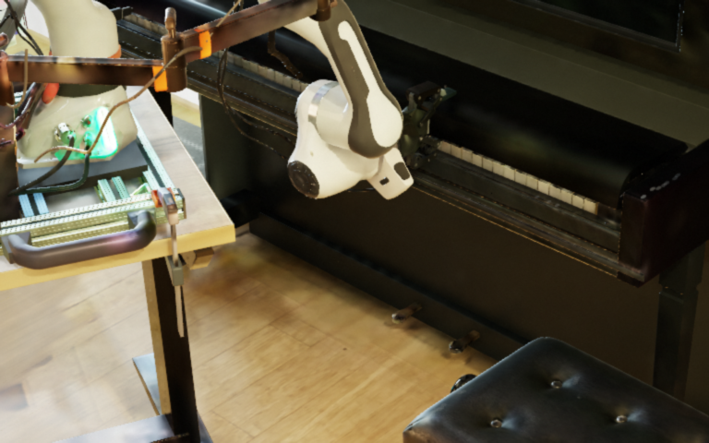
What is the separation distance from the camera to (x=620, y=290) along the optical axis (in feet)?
9.456

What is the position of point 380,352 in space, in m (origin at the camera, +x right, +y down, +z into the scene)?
(0.059, 0.294, 3.254)

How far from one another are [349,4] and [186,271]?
959 millimetres

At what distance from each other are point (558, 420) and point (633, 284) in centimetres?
24.4

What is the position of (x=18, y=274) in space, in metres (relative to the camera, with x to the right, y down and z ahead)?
(-0.513, 0.081, 2.205)

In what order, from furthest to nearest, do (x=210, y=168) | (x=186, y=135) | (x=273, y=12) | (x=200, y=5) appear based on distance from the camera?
(x=186, y=135) > (x=210, y=168) > (x=200, y=5) > (x=273, y=12)

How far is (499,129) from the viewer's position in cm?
236.9

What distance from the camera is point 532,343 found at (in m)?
2.441

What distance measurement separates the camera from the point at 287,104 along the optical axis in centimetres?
274.2

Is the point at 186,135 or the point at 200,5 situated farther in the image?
the point at 186,135

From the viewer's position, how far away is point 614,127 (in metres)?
2.358

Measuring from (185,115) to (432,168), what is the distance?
1.899 m

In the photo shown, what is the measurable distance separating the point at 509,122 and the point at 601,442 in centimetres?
54.0

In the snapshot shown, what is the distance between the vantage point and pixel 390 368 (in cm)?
320.0

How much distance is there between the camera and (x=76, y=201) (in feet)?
7.798

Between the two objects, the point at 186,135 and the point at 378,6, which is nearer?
the point at 378,6

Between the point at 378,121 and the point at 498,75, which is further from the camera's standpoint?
the point at 498,75

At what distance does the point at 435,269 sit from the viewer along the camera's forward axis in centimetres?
326.9

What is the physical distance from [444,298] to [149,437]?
0.813 metres

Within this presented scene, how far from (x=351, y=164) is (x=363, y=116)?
13.2cm

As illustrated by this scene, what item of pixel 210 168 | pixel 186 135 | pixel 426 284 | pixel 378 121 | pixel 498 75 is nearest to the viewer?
pixel 378 121

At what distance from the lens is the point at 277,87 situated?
2761mm

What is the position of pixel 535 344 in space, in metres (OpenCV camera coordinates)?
(0.305, 0.207, 2.432)
